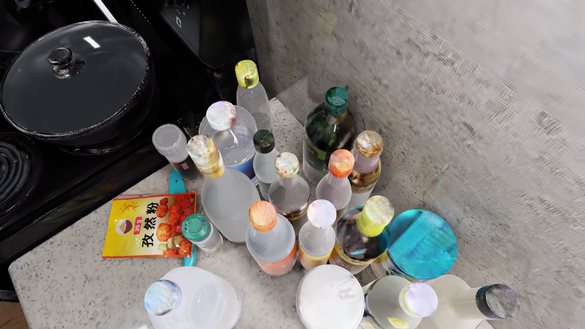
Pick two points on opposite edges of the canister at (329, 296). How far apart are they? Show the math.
Physical span ~ 8.7 cm
Edges: (295, 296), (363, 296)
Span in the image = 363 - 295 = 68 px
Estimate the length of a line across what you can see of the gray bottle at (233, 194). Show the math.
Physical span ~ 7.8 cm
Edges: (204, 210), (253, 184)
Span in the image = sqrt((253 - 204)**2 + (210 - 184)**2) = 55 px
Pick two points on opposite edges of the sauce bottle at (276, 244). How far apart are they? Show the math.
Physical span ~ 6.3 cm
Edges: (250, 254), (295, 238)
Span in the image = sqrt((295 - 250)**2 + (254 - 238)**2) = 48 px
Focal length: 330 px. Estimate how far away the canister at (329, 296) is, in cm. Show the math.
Distance from the camera = focal length * physical span / span in the image = 330 * 8.7 / 68 = 42.2 cm
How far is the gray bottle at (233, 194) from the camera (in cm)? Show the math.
Distance from the camera = focal length * physical span / span in the image = 330 * 7.8 / 55 = 46.8 cm
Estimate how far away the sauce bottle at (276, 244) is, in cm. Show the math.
Distance from the camera = focal length * physical span / span in the image = 330 * 6.3 / 48 = 43.3 cm
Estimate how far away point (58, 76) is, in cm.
57.4
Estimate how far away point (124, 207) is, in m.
0.62
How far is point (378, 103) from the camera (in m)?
0.42
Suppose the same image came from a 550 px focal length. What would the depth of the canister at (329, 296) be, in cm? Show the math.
Distance from the camera = focal length * physical span / span in the image = 550 * 8.7 / 68 = 70.4 cm
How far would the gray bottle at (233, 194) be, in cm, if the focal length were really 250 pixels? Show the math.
Distance from the camera = focal length * physical span / span in the image = 250 * 7.8 / 55 = 35.5 cm
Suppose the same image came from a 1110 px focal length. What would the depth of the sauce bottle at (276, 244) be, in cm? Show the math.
Distance from the camera = focal length * physical span / span in the image = 1110 * 6.3 / 48 = 145.7 cm
